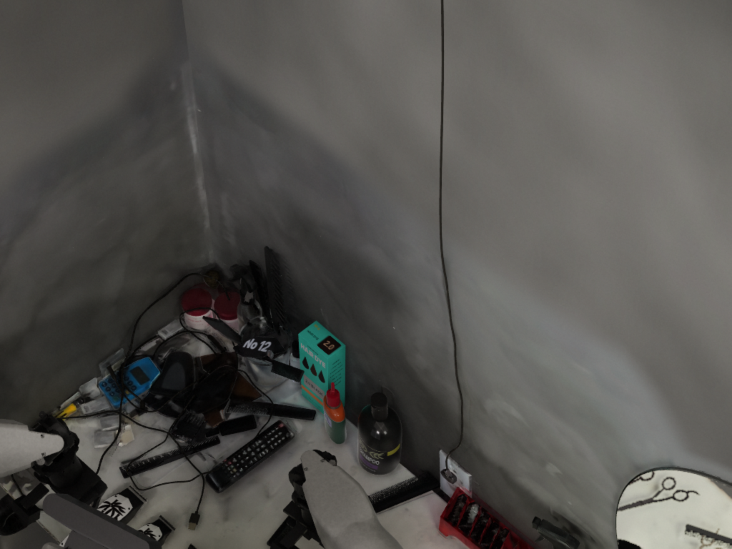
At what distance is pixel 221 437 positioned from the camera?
4412 mm

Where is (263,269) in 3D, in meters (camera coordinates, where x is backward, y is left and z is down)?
(-4.386, 0.182, -0.010)

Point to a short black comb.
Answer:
(227,427)

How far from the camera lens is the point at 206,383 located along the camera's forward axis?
175.37 inches

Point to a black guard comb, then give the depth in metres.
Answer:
(186,434), 4.404 metres

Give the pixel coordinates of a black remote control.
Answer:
(216, 477)

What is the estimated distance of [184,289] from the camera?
4.53m

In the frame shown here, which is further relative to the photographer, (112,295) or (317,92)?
(112,295)

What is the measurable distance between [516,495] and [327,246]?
1.708ft

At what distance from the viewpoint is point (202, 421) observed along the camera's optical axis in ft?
14.51

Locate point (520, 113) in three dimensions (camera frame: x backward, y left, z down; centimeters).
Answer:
(-335.0, -20.9, -21.8)

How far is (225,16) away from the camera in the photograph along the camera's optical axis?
12.774 feet

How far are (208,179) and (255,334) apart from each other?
0.971ft

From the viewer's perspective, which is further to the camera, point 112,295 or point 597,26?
point 112,295

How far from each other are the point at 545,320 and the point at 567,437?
10.52 inches

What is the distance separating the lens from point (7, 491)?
14.304ft

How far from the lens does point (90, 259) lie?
424.8 centimetres

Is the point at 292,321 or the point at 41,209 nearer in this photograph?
the point at 41,209

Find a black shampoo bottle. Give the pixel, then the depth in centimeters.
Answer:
(381, 439), 426.6 centimeters

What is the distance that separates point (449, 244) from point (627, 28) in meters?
0.76

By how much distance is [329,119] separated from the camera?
381.8 centimetres
